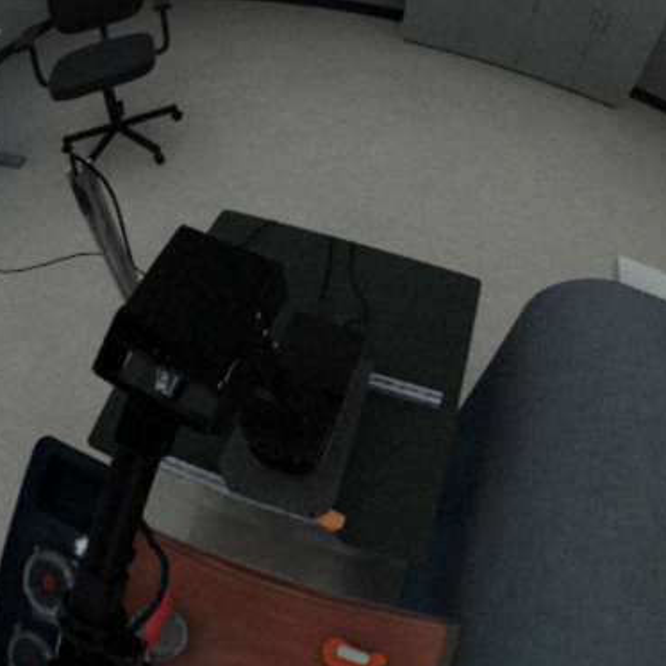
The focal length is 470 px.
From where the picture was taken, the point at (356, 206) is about 1821mm away.
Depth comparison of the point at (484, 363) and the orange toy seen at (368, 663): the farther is the point at (484, 363).
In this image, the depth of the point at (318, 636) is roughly 472mm.
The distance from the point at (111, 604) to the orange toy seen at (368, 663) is 362mm.
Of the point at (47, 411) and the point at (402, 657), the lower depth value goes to the point at (402, 657).
